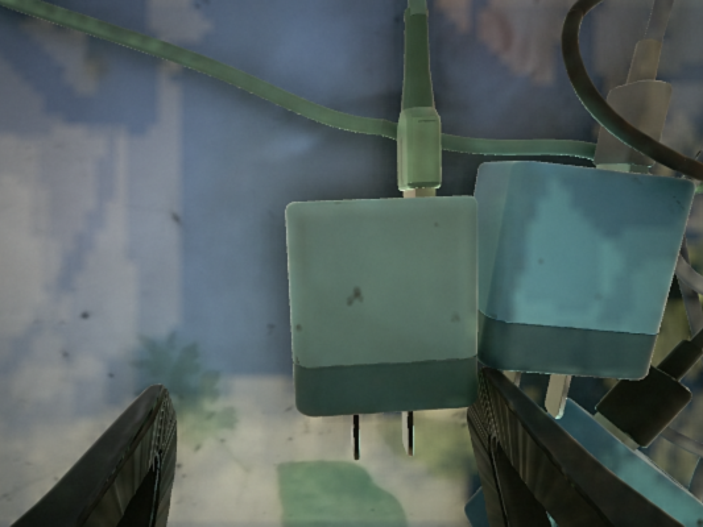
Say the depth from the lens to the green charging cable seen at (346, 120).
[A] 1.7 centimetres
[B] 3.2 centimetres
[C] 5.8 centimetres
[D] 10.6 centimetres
D

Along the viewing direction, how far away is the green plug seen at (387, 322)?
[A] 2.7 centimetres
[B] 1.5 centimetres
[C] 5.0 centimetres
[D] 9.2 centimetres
D

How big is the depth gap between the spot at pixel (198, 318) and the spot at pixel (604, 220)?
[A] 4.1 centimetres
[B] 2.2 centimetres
B

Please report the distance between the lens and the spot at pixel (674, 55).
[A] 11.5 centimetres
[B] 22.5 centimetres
A

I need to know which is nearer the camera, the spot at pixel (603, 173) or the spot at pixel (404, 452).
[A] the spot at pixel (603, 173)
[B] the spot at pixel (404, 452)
A

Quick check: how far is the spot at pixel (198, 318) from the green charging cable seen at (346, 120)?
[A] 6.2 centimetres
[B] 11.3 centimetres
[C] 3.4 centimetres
A

